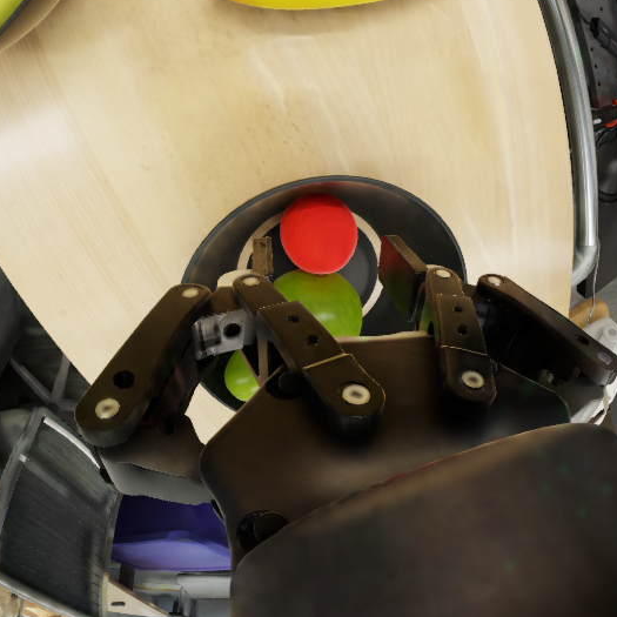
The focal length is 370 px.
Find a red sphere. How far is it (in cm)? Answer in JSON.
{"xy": [314, 236], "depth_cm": 18.9}
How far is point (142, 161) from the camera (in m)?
0.209
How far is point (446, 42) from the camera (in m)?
0.181
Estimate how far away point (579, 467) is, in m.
0.026
